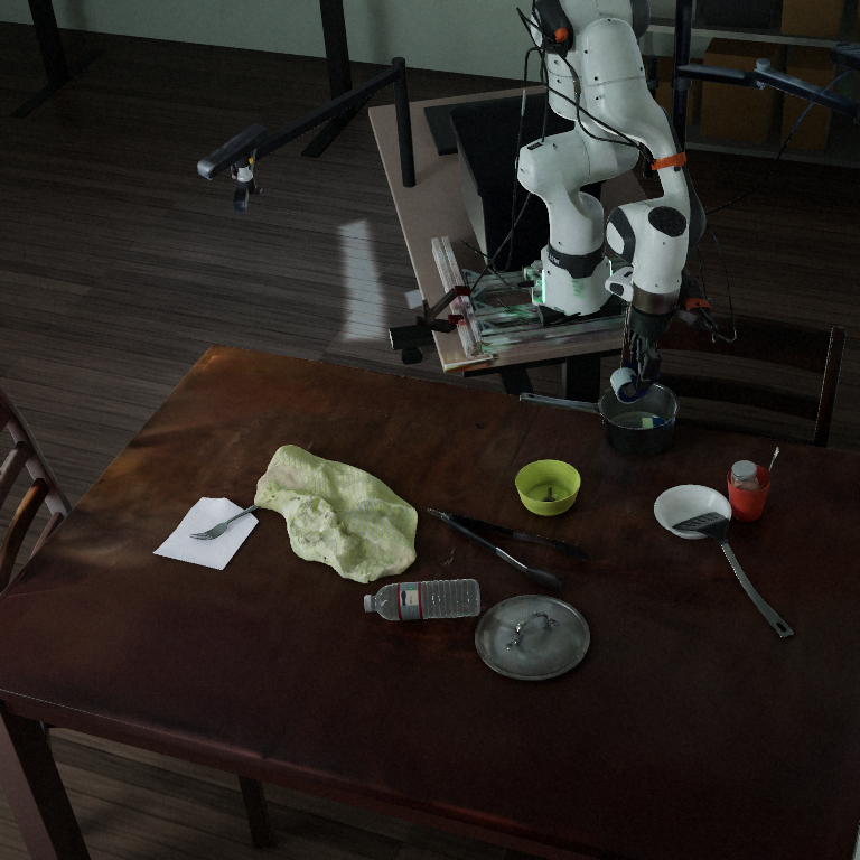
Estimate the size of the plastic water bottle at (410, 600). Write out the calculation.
Real size ≈ 18.8 cm
Edges: (370, 602), (480, 597)
Apparent size = √((480 − 370)² + (602 − 597)²) = 110 px
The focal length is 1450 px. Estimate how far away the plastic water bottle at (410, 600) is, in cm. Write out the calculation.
Distance from the camera = focal length × real size / apparent size = 1450 × 18.8 / 110 = 247.8 cm
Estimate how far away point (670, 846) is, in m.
2.105
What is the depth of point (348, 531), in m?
2.638
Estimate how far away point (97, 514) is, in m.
2.764
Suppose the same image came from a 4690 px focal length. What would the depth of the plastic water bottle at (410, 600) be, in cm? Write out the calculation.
Distance from the camera = focal length × real size / apparent size = 4690 × 18.8 / 110 = 801.6 cm
